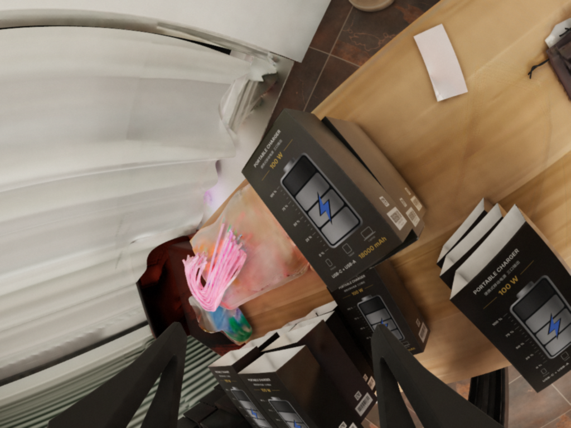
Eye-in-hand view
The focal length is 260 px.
Prompt: Along the approach direction, how far is the large black printed box located at (277, 389) past the fingertips?
Response: 5.8 cm.

Prompt: Do we move right or left to line up with the surface at (518, 264)?
Response: Right.

Prompt: Should the arm shift up or down, in the image from its camera, to be aimed at the large black printed box located at (277, 389)?
Response: Down.

